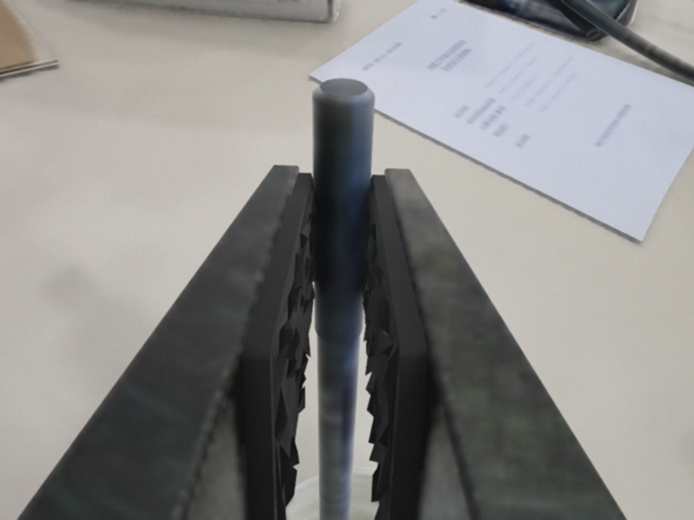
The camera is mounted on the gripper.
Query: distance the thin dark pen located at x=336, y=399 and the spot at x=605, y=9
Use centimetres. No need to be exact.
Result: 57
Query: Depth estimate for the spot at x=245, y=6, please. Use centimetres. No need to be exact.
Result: 54
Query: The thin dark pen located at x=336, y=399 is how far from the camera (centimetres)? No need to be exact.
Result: 11
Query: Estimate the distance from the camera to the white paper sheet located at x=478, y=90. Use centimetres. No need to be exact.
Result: 49
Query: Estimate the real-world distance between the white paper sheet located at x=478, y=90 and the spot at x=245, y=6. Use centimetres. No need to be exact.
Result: 24
